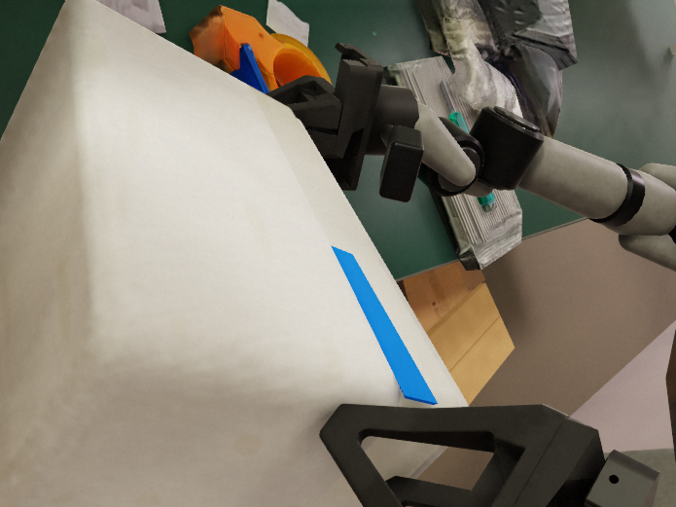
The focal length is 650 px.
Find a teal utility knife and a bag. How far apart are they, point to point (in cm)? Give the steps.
Teal utility knife: at (458, 121), depth: about 89.8 cm
Bag: at (470, 83), depth: about 90.7 cm
Gap in the image plane: about 5.8 cm
Depth gap = 90.7 - 89.8 = 0.9 cm
Straight-line distance = sqrt(gap in the image plane^2 + depth gap^2) = sqrt(5.8^2 + 0.9^2) = 5.9 cm
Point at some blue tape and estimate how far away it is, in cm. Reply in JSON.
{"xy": [358, 279], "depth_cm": 30.3}
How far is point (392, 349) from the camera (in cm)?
26.9
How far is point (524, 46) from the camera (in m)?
1.059
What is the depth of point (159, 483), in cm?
22.5
